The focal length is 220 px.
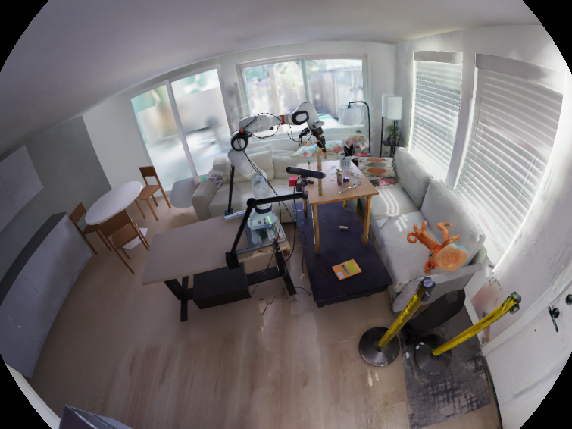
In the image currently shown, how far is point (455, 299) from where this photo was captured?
1.170 metres

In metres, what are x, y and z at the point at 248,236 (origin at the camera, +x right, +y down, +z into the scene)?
(-0.276, 0.163, 1.581)

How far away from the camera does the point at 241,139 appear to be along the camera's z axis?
1202mm

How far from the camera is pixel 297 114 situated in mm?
1238

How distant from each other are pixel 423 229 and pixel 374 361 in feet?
3.812

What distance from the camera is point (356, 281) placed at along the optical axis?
1.513 metres

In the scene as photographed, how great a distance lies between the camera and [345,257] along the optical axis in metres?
1.714

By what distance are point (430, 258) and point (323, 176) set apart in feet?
3.906

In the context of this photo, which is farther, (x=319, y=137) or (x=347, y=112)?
(x=347, y=112)

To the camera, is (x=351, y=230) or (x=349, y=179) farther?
(x=351, y=230)

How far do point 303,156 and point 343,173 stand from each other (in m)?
1.288

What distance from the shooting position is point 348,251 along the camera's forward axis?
176.0cm

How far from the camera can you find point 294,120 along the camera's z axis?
4.127ft

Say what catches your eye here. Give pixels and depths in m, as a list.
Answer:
- yellow post (439,357): 1.148 m
- patterned cushion (373,164): 2.550 m
- shelf lamp (390,108): 2.510 m

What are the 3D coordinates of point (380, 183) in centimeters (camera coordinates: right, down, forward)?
(114.8, -37.1, 247.5)

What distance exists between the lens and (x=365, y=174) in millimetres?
2589

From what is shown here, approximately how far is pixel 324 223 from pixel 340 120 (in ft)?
4.985

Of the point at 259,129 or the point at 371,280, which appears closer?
the point at 259,129
